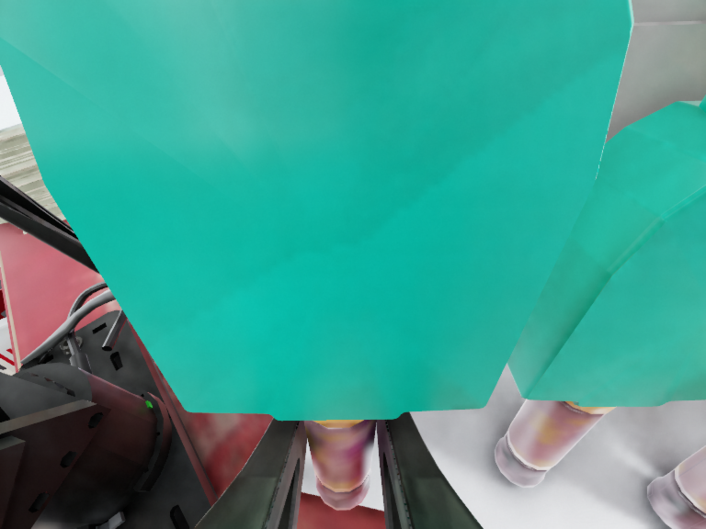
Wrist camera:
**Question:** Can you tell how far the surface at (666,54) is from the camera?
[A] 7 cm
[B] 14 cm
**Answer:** [A] 7 cm

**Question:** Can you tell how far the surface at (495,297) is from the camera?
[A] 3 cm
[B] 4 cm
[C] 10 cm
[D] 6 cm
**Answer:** [B] 4 cm

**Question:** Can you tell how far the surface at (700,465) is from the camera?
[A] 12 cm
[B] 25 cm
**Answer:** [A] 12 cm

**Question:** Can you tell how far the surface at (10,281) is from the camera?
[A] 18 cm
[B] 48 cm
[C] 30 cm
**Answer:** [C] 30 cm

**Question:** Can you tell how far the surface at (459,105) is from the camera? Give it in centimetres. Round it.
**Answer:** 3 cm

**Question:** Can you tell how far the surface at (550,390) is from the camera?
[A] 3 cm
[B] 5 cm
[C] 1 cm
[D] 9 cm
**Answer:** [D] 9 cm

